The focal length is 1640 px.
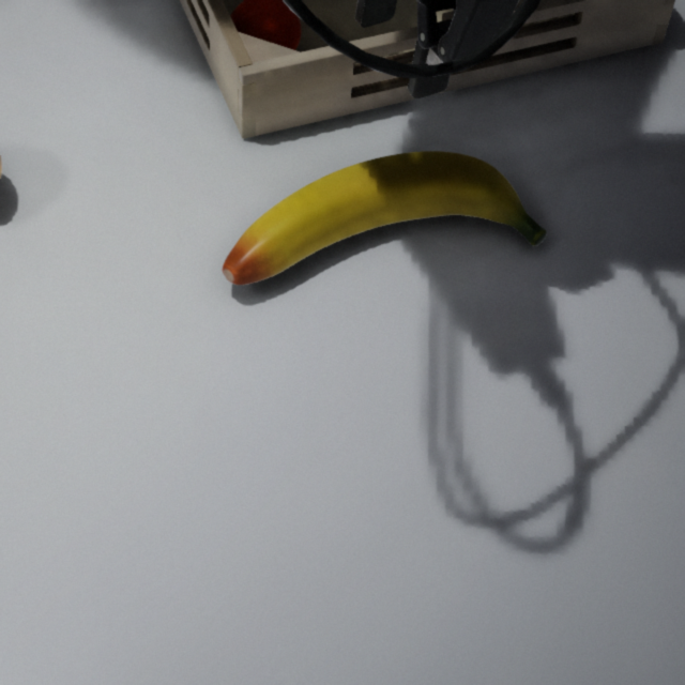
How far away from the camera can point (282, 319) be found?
89.1cm

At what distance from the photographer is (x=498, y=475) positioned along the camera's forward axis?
84.1 centimetres

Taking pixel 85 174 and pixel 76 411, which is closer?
pixel 76 411

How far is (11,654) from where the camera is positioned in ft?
2.519

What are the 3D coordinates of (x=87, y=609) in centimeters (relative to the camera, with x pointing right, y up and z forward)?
(-12.2, -12.8, 78.3)

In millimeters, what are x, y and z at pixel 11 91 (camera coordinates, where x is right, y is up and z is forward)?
(-198, 150, 978)

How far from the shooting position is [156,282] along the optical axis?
901mm

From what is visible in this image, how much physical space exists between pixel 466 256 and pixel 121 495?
0.243 meters

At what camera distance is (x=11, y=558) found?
797 mm

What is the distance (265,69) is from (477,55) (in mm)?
272

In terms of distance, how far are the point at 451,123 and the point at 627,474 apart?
256mm

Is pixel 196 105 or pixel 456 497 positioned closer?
pixel 456 497

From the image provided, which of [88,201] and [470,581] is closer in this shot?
[470,581]

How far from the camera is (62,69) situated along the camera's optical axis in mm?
991

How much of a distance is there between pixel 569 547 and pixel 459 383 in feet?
0.360

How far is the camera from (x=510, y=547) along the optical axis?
2.679 feet

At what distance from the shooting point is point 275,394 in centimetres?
86.2
